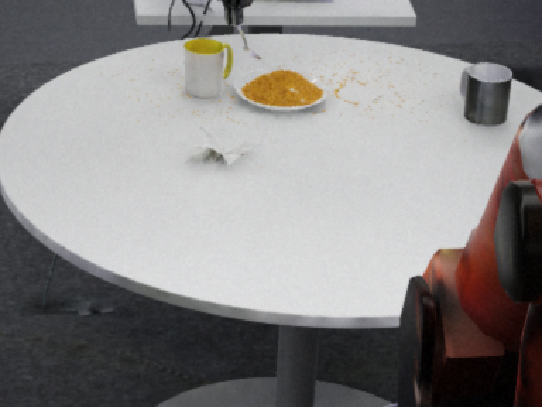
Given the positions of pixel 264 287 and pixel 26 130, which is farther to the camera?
pixel 26 130

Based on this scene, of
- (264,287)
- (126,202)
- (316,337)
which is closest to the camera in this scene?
(264,287)

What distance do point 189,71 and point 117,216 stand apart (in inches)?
21.32

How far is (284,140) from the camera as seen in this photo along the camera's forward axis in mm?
4139

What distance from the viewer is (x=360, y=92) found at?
4.360 m

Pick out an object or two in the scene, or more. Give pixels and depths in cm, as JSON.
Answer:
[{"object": "black mug", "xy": [484, 88], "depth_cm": 420.7}, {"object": "plate", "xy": [259, 72], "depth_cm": 437.6}, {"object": "crumpled wrapper", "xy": [212, 144], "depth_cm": 400.4}]

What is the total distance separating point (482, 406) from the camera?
236.2 cm

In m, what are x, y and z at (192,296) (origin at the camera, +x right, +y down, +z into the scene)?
(-0.131, 0.154, 3.585)

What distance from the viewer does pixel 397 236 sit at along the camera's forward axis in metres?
3.816

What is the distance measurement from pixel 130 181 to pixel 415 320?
165.1cm

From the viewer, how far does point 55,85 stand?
4.303m

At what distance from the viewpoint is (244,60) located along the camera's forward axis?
4.472 metres

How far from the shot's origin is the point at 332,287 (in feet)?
11.939

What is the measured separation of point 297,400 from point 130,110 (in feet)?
2.178

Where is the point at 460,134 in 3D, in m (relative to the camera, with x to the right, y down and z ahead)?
(0.372, -0.134, 4.209)

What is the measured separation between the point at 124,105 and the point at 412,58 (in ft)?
2.182

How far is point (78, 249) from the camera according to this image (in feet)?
12.154
